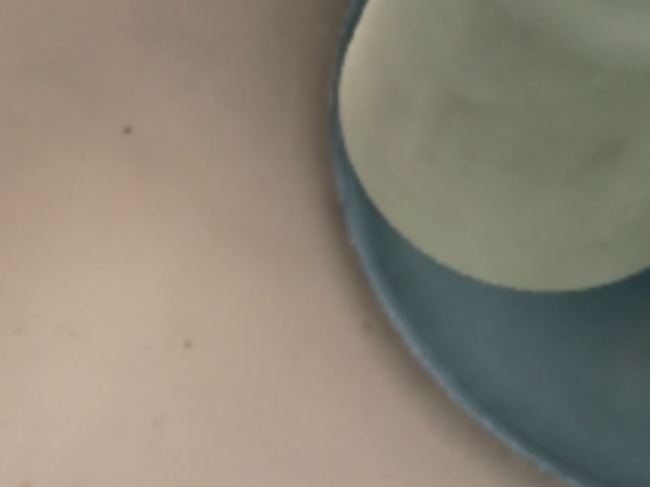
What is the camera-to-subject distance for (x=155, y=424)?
1.093 ft

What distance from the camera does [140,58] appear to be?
1.183 ft

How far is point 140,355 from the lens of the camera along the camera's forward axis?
0.338 metres

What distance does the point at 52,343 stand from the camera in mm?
338

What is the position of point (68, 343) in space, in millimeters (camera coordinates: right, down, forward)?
(-57, 22, 338)

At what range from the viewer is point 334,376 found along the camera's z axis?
13.34 inches

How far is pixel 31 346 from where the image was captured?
337 millimetres

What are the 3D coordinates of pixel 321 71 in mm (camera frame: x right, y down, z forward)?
(-1, -40, 362)

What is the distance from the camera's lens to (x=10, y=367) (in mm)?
335

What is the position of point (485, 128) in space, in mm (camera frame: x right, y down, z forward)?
(25, -18, 244)

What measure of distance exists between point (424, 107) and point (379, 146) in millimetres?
25

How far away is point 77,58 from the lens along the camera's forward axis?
36.0 cm

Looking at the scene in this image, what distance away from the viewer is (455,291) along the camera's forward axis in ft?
1.127
